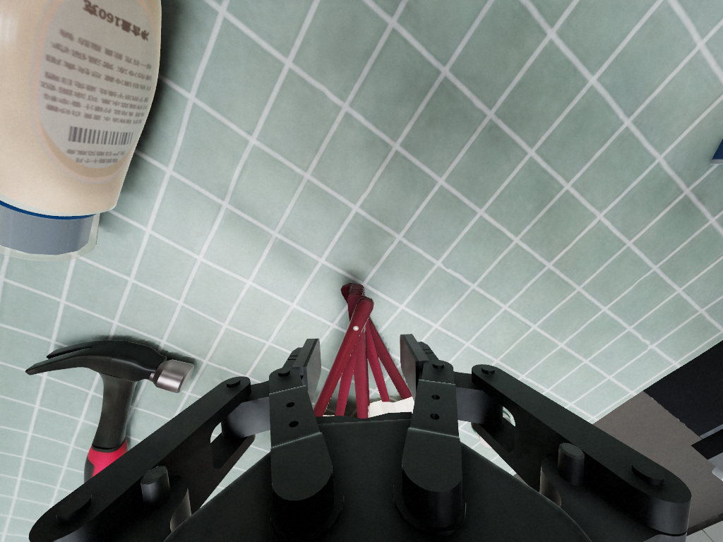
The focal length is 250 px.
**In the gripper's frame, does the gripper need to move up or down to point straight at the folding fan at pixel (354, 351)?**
Down

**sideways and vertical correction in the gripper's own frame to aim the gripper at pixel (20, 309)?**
Left: 266 mm; up: 12 mm

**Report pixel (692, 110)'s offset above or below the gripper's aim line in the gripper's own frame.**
Up: 148 mm

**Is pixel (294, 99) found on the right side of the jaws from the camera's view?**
No

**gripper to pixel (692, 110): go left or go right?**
right

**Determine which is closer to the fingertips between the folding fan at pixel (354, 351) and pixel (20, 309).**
folding fan at pixel (354, 351)

